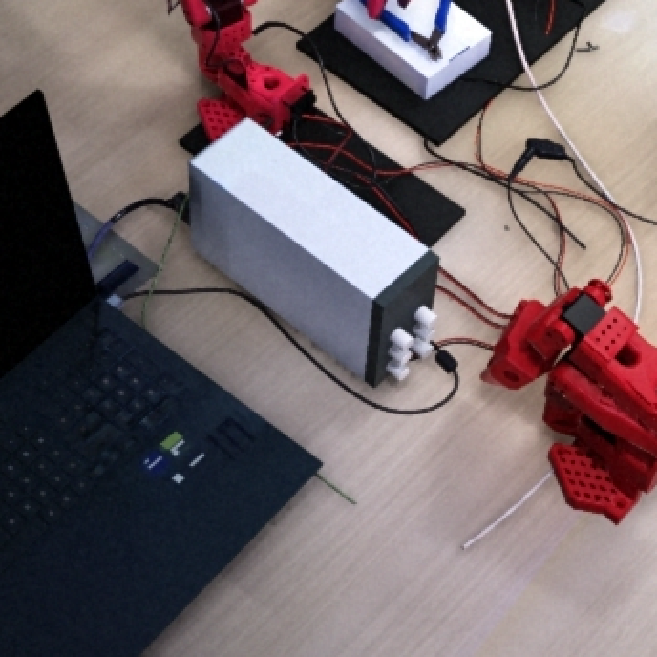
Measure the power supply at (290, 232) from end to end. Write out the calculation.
Actual size ≈ 25.6 cm
Edge pixels: (193, 157), (429, 340)
Apparent size = √((429 - 193)² + (340 - 157)²) = 299 px
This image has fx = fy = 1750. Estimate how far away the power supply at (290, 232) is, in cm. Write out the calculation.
Depth = focal length × actual size / apparent size = 1750 × 25.6 / 299 = 149.8 cm
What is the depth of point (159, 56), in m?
1.743
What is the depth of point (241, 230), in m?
1.510
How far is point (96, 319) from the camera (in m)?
1.518
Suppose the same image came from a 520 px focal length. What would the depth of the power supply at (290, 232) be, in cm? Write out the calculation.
Depth = focal length × actual size / apparent size = 520 × 25.6 / 299 = 44.5 cm
